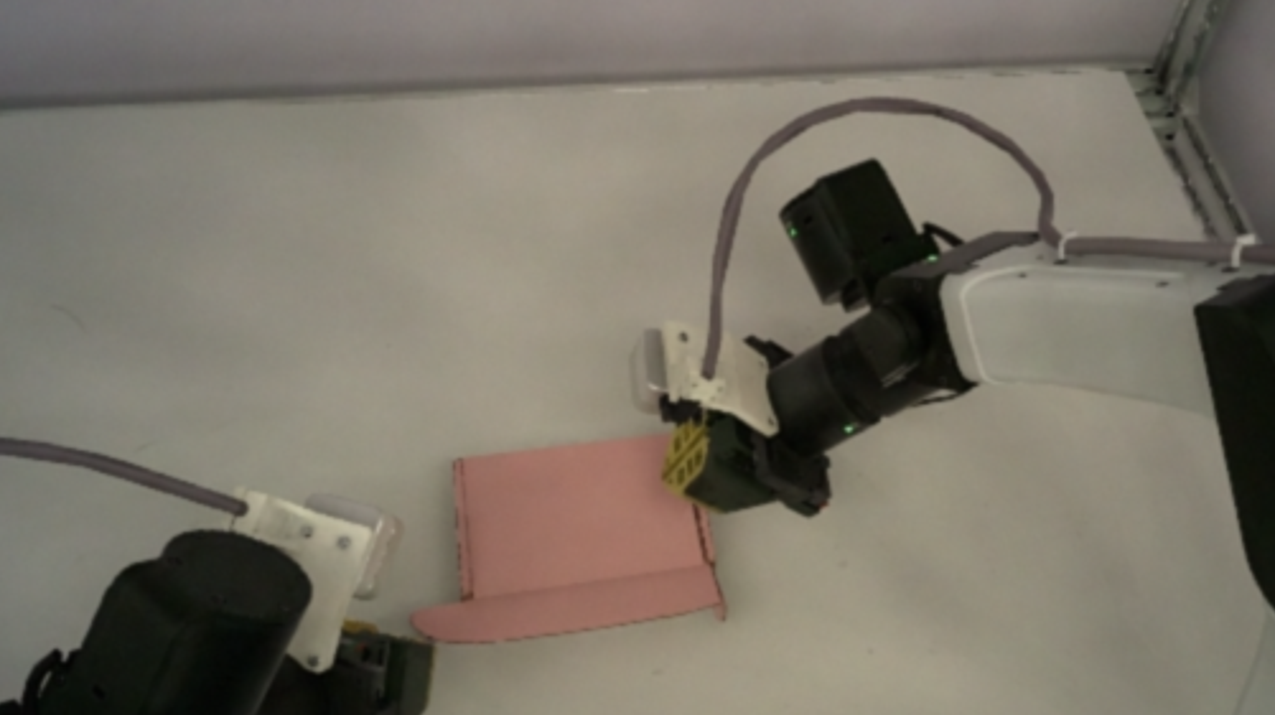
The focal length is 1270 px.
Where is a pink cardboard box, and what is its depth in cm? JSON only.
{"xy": [573, 510], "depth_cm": 79.4}
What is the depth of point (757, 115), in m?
1.077
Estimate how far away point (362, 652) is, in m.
0.593
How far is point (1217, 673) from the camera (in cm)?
82.2
